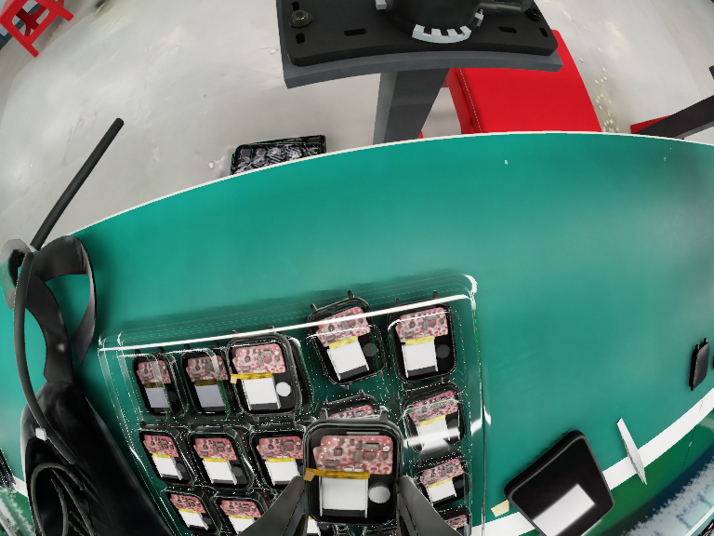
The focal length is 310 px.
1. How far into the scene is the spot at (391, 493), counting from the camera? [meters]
0.099 m from the camera.
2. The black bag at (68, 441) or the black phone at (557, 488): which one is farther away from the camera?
That's the black phone.
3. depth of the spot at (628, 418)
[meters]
I'd estimate 0.184 m.
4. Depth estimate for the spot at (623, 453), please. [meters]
The spot at (623, 453) sits about 0.184 m away.
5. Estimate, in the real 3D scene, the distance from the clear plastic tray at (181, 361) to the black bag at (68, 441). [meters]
I'd say 0.135 m.
